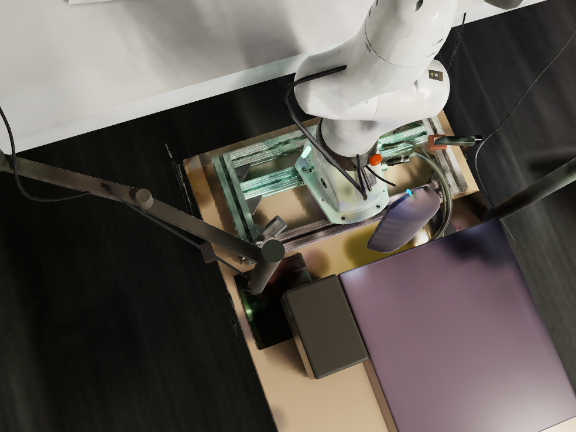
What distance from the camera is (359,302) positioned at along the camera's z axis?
1290 mm

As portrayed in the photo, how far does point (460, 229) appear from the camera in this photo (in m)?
1.444

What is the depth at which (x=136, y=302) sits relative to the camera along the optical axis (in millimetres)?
2260

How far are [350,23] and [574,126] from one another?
1.552 meters

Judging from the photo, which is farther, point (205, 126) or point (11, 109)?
point (205, 126)

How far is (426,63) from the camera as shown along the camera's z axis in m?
0.903

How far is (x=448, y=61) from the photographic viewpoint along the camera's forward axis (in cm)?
260.1

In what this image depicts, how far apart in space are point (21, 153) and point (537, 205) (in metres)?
1.904

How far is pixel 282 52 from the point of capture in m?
1.372

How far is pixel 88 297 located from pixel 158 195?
426mm

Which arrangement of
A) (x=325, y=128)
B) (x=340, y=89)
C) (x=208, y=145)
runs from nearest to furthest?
(x=340, y=89) < (x=325, y=128) < (x=208, y=145)

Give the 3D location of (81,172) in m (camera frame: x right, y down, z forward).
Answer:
(-0.734, -0.153, 2.341)

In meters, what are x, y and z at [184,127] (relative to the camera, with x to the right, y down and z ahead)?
(-0.379, -0.325, 2.421)

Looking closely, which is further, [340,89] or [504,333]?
[504,333]

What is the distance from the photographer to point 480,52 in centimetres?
262.5

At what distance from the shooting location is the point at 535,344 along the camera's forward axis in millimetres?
1308

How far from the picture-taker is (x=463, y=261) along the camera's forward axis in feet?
4.370

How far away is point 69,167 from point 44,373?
0.712 metres

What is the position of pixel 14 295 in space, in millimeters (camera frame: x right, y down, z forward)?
(-919, 269, 2222)

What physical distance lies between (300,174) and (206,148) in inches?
42.75

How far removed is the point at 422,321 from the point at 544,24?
6.148ft

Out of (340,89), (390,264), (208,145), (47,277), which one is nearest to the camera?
(340,89)

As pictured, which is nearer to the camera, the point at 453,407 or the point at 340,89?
the point at 340,89
